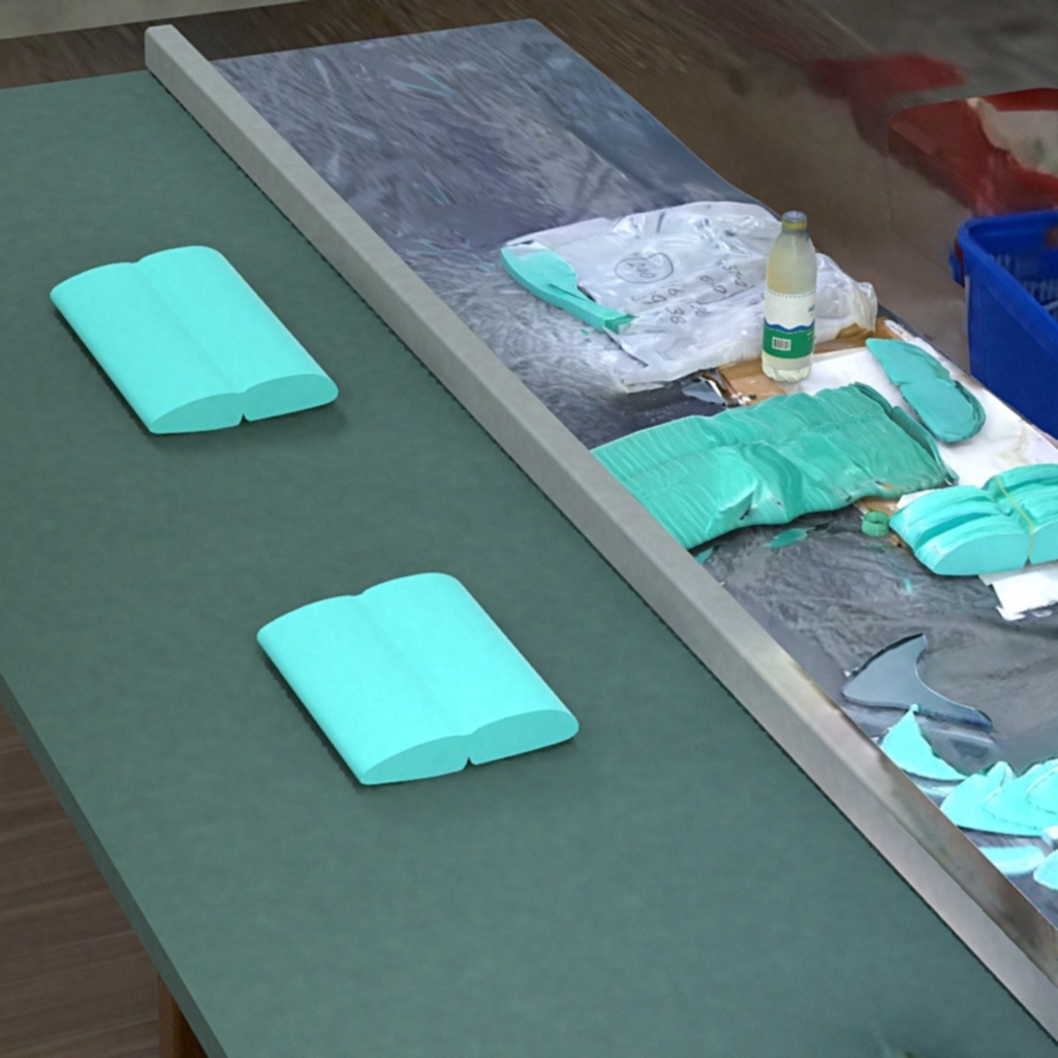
<question>Next: overall length of the translucent bottle at (787, 362).</question>
<answer>0.20 metres</answer>
<question>To pick up the translucent bottle at (787, 362), how wide is it across?</question>
<answer>0.06 metres</answer>
